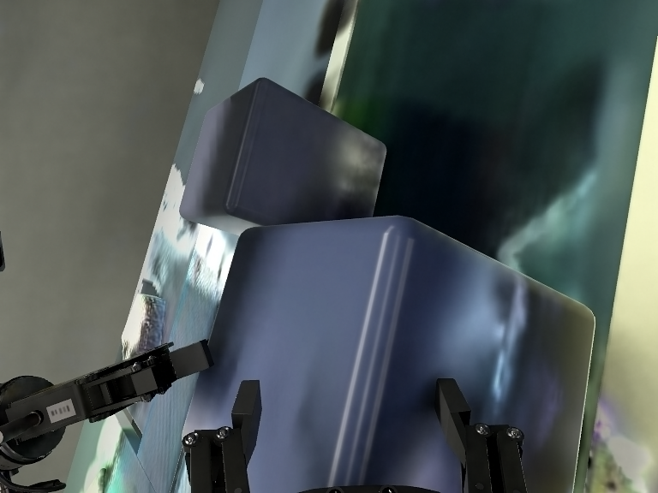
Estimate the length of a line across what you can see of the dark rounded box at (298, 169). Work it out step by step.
Real size ≈ 22.8 cm
Opposite edges: (197, 141), (377, 191)
Size in pixels = sqrt((377 - 197)^2 + (191 - 141)^2) = 187 px
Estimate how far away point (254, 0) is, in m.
1.300
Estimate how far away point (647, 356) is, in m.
0.278
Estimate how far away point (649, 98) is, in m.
0.317
